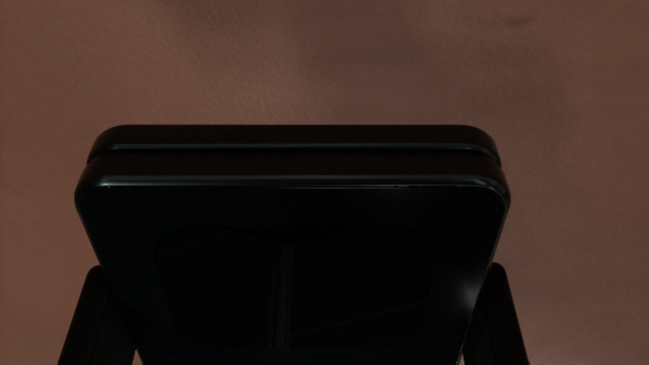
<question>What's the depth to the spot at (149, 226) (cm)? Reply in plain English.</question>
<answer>From the lens, the spot at (149, 226) is about 10 centimeters away.</answer>
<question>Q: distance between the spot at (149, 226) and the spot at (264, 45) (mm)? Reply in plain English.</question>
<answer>The 3D distance between the spot at (149, 226) and the spot at (264, 45) comes to 97 millimeters.</answer>
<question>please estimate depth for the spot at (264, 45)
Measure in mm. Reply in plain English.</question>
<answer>Relative to the camera, the spot at (264, 45) sits at a depth of 186 millimeters.</answer>
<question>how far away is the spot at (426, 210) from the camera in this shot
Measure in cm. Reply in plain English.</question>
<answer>The range from the camera to the spot at (426, 210) is 10 centimeters.</answer>
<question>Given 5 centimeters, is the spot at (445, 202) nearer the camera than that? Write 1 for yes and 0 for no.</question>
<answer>0</answer>
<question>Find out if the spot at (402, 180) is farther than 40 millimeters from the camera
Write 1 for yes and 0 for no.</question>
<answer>1</answer>
